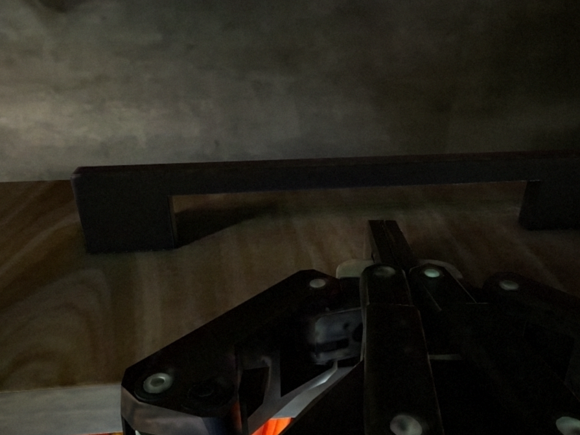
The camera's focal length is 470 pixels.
Now determine: the surface at <457, 292> or the surface at <314, 30>, which is farther from the camera?
Answer: the surface at <314, 30>
Now determine: the surface at <432, 85> or the surface at <227, 256>, which is farther from the camera?
Answer: the surface at <432, 85>
Now determine: the surface at <496, 335> or the surface at <510, 118>, which is farther from the camera?
Answer: the surface at <510, 118>
